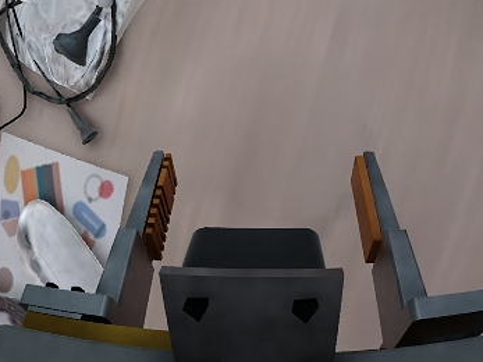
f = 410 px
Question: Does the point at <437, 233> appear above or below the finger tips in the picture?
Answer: below

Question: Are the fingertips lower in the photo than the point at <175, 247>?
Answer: no

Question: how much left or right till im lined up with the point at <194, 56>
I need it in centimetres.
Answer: 5.8 cm left

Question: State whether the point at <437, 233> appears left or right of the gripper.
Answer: right

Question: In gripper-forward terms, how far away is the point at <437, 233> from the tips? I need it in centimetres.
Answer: 6.1 cm

